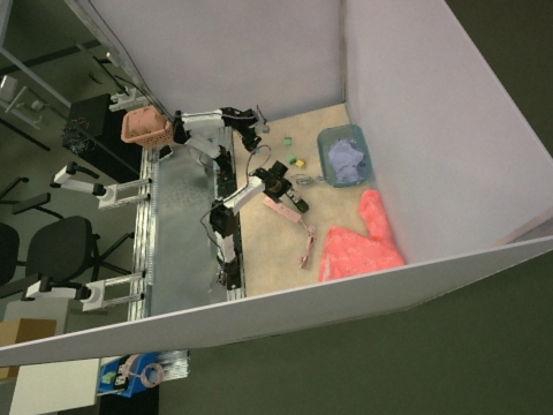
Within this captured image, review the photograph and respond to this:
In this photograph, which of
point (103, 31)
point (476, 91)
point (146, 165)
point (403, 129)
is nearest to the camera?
point (476, 91)

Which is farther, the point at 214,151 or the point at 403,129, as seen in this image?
the point at 214,151

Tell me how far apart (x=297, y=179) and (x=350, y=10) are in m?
0.775

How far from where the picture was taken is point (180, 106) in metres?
1.643

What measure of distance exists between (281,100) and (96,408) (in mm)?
1957

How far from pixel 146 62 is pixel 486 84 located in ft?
4.727

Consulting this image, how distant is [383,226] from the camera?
4.199 ft

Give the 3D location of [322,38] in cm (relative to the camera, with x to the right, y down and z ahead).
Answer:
(22.7, -83.0, 136.3)

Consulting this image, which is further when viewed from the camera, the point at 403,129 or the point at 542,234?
the point at 403,129

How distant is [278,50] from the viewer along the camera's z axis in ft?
4.575

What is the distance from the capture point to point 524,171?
0.384m

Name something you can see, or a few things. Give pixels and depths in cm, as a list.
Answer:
- pink power strip (293, 217): 142.1 cm
- purple cloth (347, 155): 144.2 cm
- teal plastic basin (349, 129): 151.3 cm

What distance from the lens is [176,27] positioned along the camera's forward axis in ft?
4.114

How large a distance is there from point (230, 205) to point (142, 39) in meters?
0.884

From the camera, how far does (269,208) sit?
150.9 cm

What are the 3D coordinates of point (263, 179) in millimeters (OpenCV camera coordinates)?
(-49, -113, 1120)

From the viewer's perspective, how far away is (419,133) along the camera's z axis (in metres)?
0.724

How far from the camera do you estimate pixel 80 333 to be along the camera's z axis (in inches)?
15.73
